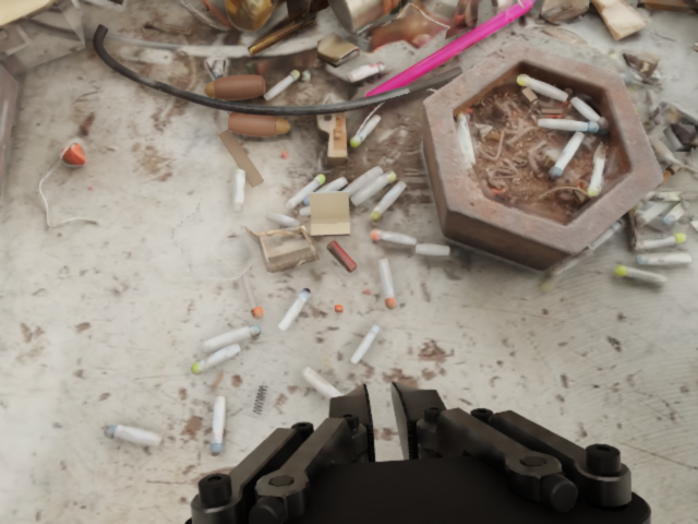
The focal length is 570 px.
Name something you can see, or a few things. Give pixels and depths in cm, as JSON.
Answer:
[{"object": "small open tan box", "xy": [297, 243], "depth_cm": 31.0}, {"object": "brown hexagonal container", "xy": [493, 192], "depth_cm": 28.4}]

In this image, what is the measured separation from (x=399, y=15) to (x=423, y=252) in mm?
148

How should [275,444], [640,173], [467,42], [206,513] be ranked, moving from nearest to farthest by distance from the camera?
1. [206,513]
2. [275,444]
3. [640,173]
4. [467,42]

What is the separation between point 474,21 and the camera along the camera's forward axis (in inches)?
13.79

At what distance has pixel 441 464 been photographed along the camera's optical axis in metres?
0.134

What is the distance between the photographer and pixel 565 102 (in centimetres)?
30.0

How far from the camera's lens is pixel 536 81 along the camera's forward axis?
11.74 inches

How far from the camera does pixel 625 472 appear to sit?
111 millimetres

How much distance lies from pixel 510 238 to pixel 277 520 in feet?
0.657

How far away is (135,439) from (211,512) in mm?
190

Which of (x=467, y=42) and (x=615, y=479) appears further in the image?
(x=467, y=42)

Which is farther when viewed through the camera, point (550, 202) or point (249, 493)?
point (550, 202)

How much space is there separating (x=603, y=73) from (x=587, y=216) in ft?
0.267

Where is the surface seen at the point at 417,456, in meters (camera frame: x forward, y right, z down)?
(0.168, 0.020, 0.057)

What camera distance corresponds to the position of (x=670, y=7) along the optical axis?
0.355 meters

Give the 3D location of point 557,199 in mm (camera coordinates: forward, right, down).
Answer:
(282, 103, -31)

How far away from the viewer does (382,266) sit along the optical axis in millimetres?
305

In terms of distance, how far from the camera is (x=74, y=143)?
0.324m
